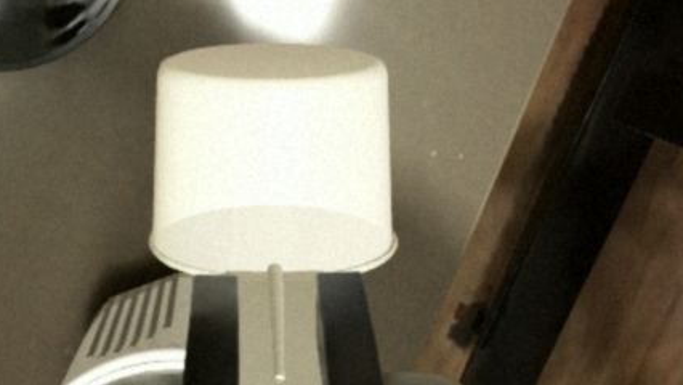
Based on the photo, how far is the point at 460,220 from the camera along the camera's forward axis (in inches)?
16.62

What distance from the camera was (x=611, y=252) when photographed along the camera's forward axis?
4.727 feet

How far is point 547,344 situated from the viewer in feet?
4.394

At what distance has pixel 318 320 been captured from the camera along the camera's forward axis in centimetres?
16.5

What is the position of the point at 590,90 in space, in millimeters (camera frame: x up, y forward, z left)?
(117, 1283, -284)

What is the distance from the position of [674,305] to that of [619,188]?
254mm

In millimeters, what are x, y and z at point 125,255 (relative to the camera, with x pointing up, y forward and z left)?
(-24, 407, 80)

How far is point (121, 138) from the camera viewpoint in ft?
1.305

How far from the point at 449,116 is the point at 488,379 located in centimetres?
97.4

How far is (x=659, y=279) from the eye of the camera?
57.38 inches

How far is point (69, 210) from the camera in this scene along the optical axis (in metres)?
0.401

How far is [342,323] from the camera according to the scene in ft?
0.514

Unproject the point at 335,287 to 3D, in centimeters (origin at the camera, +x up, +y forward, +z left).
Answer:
(-1.4, 16.7, 0.1)

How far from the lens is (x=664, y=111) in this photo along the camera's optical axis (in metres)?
1.149
